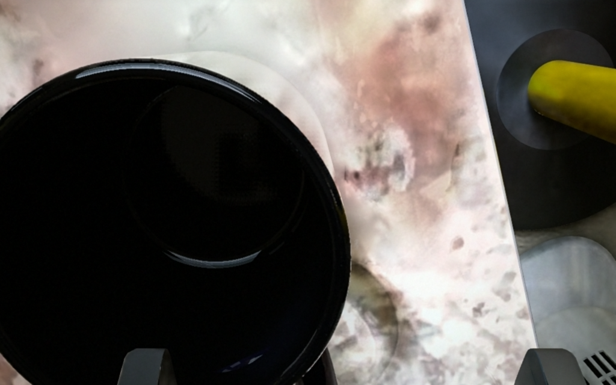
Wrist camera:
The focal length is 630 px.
1. Nearer to camera: point (556,209), or point (234,378)?
point (234,378)
2. 6 centimetres: is point (85,355) farther than that from the camera? (yes/no)
yes
3. If you stretched a string from point (556,209) straight to point (85,355), how long would it be?
~71.4 centimetres
4. What's the as-the-crow-flies distance from point (582,25) to point (512,208)?
~22.3 centimetres
5. Let me know the depth of point (280,228).
~22.4 centimetres
6. Which sits further from the lens, point (110,240) or point (582,25)?
point (582,25)
7. From the camera's point of view, is point (512,208) more than 42 centimetres away? (yes/no)
yes
